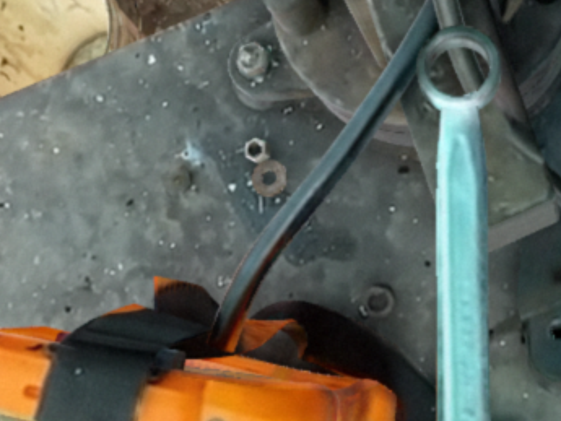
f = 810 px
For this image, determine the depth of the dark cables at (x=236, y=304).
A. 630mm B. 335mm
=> B.
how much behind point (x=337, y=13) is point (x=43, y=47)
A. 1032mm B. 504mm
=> A.
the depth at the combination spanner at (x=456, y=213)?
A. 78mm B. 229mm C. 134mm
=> B.
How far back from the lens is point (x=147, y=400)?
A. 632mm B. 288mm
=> B.
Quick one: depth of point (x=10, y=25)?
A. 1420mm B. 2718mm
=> A.
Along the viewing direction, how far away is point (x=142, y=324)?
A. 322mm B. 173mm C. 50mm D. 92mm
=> A.
